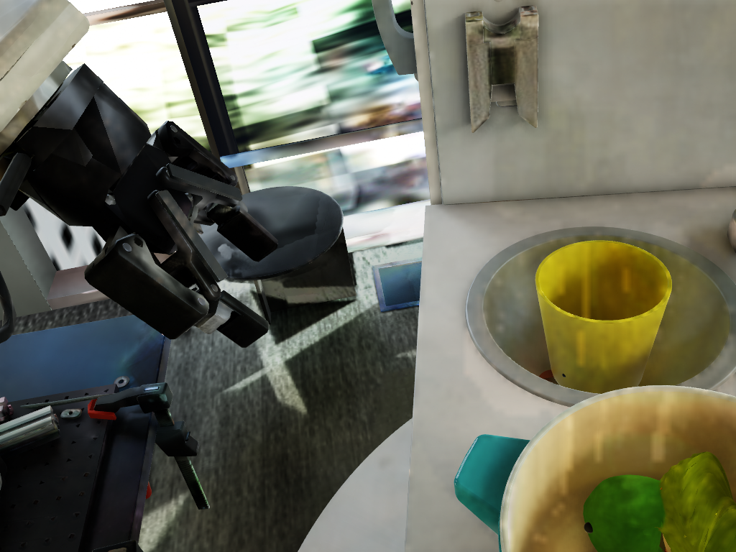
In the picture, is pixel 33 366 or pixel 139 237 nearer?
pixel 139 237

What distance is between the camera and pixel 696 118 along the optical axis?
47.8 centimetres

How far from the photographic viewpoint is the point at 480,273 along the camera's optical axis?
1.538 feet

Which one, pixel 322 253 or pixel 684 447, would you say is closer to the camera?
pixel 684 447

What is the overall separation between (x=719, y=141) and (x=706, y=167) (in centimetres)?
2.1

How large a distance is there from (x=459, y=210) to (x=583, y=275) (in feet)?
0.376

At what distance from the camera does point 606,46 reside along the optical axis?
45.3 cm

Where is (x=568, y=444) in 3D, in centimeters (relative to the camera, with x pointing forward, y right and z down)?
(27.7, 7.9, 6.7)

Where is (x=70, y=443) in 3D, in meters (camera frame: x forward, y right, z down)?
(0.827, -0.351, 0.198)

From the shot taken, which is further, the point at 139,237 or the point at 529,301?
the point at 529,301

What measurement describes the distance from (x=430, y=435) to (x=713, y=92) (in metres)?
0.299

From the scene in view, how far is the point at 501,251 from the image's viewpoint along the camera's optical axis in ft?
1.587

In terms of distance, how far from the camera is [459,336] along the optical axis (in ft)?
1.406

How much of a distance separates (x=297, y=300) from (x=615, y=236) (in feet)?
6.091

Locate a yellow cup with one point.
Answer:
(587, 315)

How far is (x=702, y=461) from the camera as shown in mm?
261

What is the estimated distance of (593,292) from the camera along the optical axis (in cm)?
46.5

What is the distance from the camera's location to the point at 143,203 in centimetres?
38.1
